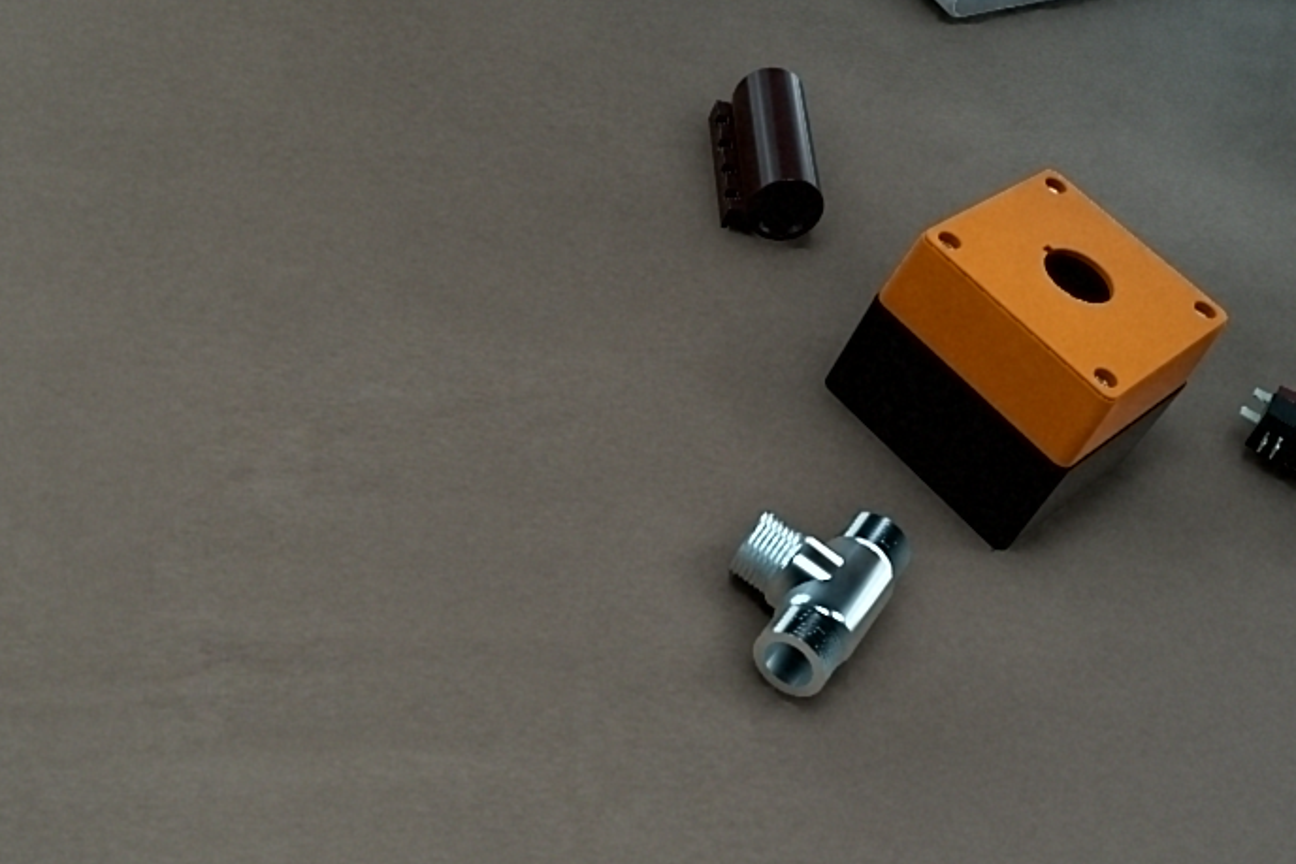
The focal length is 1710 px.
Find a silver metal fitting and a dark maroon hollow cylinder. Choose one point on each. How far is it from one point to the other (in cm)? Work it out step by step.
Silver metal fitting: at (839, 603), depth ≈ 44.5 cm
Dark maroon hollow cylinder: at (761, 130), depth ≈ 58.4 cm
Difference across the image ≈ 13.5 cm
Depth difference = 58.4 − 44.5 = 13.9 cm
Straight-line distance = √(difference across the image² + depth difference²) = √(13.5² + 13.9²) = 19.4 cm
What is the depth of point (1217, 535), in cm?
54.5
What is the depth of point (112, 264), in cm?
48.4
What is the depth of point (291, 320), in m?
0.489
